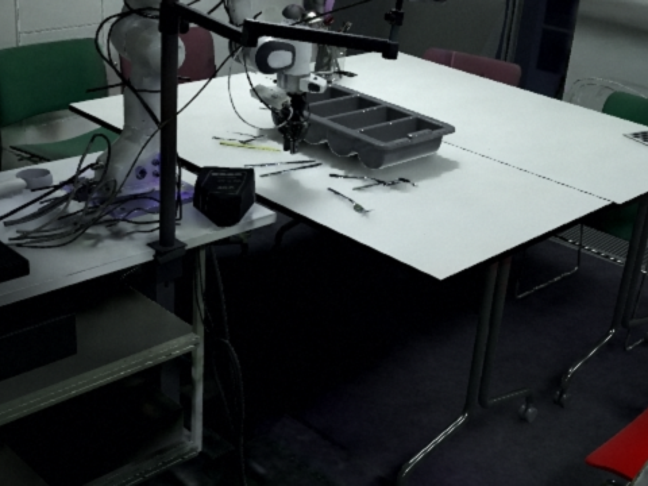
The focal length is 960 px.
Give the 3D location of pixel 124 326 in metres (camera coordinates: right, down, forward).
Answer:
(-0.488, 0.204, 2.367)

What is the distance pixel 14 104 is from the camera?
348.3 cm

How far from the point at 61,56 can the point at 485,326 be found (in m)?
1.995

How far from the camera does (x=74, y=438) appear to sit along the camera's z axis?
7.557ft

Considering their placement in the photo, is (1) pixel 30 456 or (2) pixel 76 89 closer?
(1) pixel 30 456

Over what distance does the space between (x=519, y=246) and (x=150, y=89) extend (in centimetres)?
94.7

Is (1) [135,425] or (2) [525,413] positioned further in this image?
(2) [525,413]

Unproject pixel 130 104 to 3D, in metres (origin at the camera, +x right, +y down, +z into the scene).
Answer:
(-0.455, -0.325, 2.269)

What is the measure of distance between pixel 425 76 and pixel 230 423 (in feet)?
5.984

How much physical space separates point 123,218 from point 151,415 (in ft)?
1.823

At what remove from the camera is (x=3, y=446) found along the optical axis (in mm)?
2416

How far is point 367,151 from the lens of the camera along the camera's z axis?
2.665 m

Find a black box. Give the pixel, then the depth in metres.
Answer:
[232,199], 2.207 metres

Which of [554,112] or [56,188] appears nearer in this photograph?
[56,188]

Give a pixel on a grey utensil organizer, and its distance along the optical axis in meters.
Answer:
(402, 135), 2.819 meters

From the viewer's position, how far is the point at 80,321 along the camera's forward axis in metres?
2.371

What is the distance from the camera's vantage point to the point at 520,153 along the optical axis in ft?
9.567

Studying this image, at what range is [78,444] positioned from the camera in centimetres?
228.0

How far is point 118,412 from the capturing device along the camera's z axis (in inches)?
94.86
